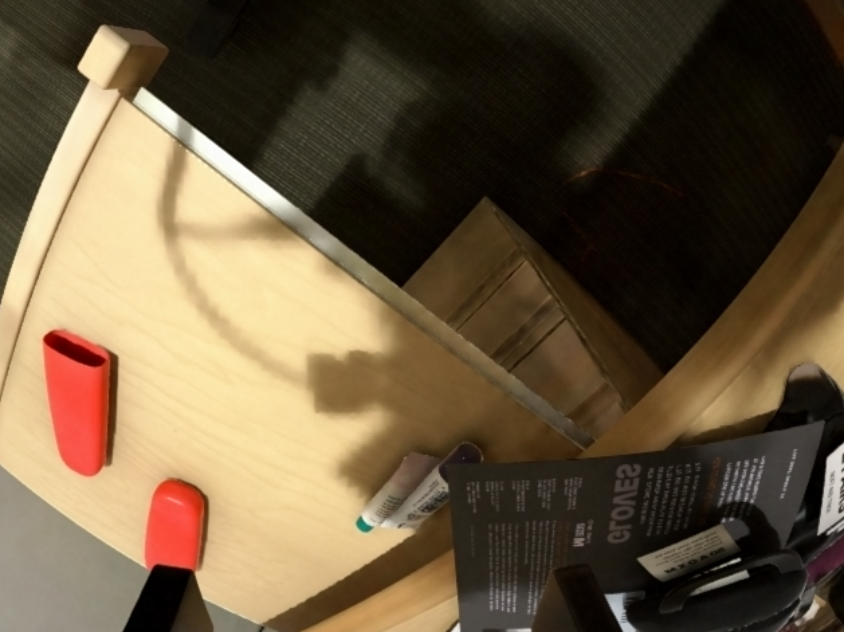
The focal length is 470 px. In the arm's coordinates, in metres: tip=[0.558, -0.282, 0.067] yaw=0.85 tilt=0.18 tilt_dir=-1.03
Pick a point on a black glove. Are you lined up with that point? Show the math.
Black glove: pixel (701, 611)
Where the gripper would land: (387, 283)
Error right in the picture ≈ 0.130 m
Error up in the picture ≈ -0.087 m
Picture right, in the arm's axes = (cos(yaw), sin(yaw)) = (cos(0.85), sin(0.85)) = (0.660, 0.751)
Picture up, in the arm's axes = (-sin(yaw), cos(yaw)) = (-0.751, 0.660)
Move = error right * picture right + error up * picture up = 0.130 * (0.660, 0.751) + (-0.087) * (-0.751, 0.660) = (0.151, 0.040) m
New position = tip + move = (0.558, -0.282) + (0.151, 0.040) = (0.709, -0.242) m
Distance to move = sqrt(0.151^2 + 0.040^2) = 0.156 m
Lined up (within 0.02 m)? 0.156 >= 0.02, so no
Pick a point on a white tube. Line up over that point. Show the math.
White tube: pixel (397, 490)
Where the gripper would land: (387, 283)
Error right in the picture ≈ 0.009 m
Error up in the picture ≈ -0.120 m
Picture right, in the arm's axes = (cos(yaw), sin(yaw)) = (cos(0.85), sin(0.85)) = (0.660, 0.751)
Picture up, in the arm's axes = (-sin(yaw), cos(yaw)) = (-0.751, 0.660)
Move = error right * picture right + error up * picture up = 0.009 * (0.660, 0.751) + (-0.120) * (-0.751, 0.660) = (0.096, -0.072) m
New position = tip + move = (0.558, -0.282) + (0.096, -0.072) = (0.654, -0.354) m
Distance to move = sqrt(0.096^2 + (-0.072)^2) = 0.120 m
Lined up to begin with (within 0.02 m)? 0.120 >= 0.02, so no
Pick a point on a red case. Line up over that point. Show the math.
Red case: pixel (87, 372)
Where the gripper would land: (387, 283)
Error right in the picture ≈ -0.155 m
Error up in the picture ≈ -0.046 m
Picture right, in the arm's axes = (cos(yaw), sin(yaw)) = (cos(0.85), sin(0.85)) = (0.660, 0.751)
Picture up, in the arm's axes = (-sin(yaw), cos(yaw)) = (-0.751, 0.660)
Move = error right * picture right + error up * picture up = -0.155 * (0.660, 0.751) + (-0.046) * (-0.751, 0.660) = (-0.068, -0.147) m
New position = tip + move = (0.558, -0.282) + (-0.068, -0.147) = (0.490, -0.429) m
Distance to move = sqrt((-0.068)^2 + (-0.147)^2) = 0.162 m
Lined up to begin with (within 0.02 m)? 0.162 >= 0.02, so no
